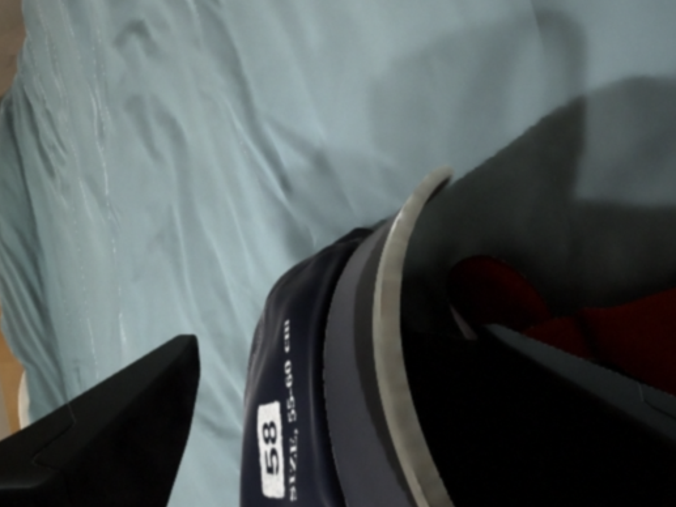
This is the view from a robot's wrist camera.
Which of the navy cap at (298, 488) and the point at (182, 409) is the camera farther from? the navy cap at (298, 488)
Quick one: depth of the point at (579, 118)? 146 millimeters
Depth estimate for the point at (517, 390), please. 93 millimeters
